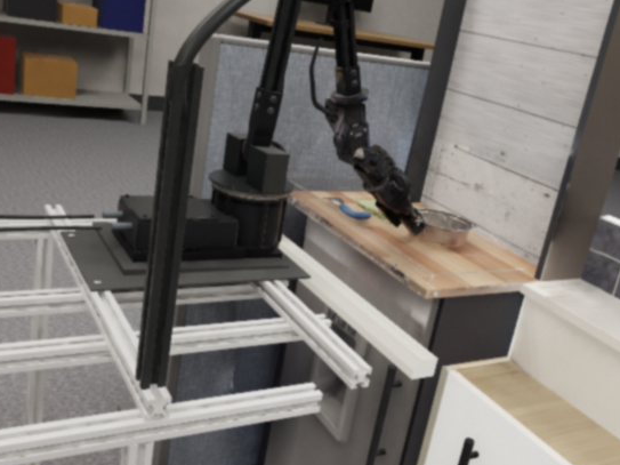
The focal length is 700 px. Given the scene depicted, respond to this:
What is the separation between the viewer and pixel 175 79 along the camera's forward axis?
48.0cm

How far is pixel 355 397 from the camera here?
3.419 feet

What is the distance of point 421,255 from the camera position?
0.988 m

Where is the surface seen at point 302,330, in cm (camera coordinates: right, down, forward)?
(-0.8, 10.2, 73.1)

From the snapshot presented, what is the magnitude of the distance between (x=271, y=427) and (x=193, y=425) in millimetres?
731

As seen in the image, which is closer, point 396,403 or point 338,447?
point 396,403

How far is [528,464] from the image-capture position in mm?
811

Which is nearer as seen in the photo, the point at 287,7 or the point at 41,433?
the point at 41,433

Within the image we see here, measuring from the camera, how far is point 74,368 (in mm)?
1653

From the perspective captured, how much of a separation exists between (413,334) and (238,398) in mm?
374

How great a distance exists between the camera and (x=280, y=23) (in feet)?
2.616

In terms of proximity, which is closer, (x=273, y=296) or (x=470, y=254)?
(x=273, y=296)

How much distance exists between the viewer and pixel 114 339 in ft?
2.056

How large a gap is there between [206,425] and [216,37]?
2.174 feet

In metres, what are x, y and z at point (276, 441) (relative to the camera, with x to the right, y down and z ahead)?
(-0.060, 0.376, 1.269)

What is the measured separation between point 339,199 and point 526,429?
1.569 ft

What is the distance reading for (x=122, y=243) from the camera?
801 millimetres
